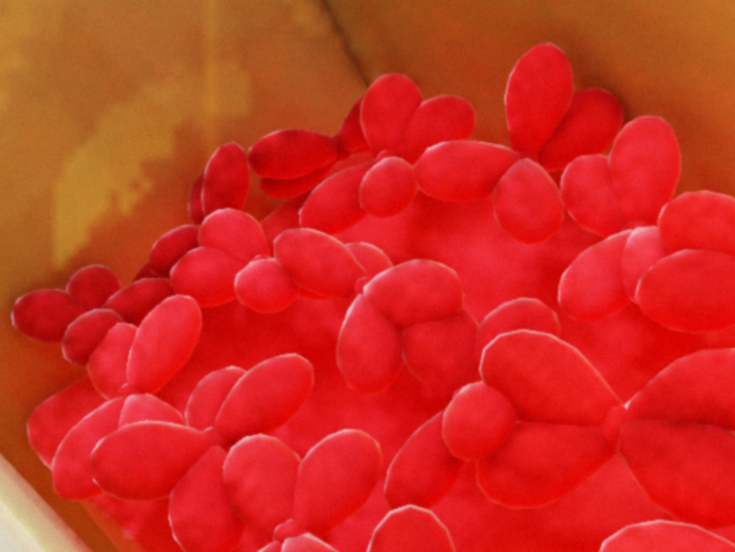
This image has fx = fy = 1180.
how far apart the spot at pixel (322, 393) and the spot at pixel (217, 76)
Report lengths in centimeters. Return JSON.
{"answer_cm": 22.5}
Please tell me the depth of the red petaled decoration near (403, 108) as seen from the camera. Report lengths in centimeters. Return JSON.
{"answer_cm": 61.8}
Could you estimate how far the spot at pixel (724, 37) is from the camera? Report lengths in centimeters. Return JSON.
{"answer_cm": 48.0}
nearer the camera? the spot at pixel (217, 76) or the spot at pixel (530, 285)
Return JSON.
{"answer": "spot at pixel (530, 285)"}
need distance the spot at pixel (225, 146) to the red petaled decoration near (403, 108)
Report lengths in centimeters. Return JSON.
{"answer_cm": 10.4}
